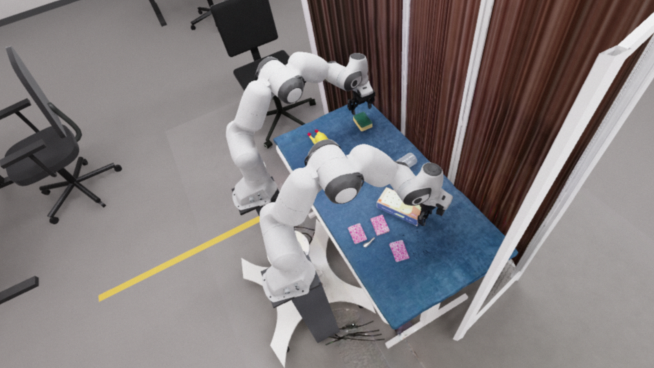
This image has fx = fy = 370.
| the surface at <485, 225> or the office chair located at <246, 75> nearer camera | the surface at <485, 225> |
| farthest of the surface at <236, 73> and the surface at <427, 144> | the surface at <236, 73> |
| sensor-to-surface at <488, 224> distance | 155 centimeters |
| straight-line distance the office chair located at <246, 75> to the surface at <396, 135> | 145 centimeters |
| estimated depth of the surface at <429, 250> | 152 centimeters |
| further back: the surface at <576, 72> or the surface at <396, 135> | the surface at <396, 135> |
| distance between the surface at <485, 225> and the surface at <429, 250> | 27 centimeters |
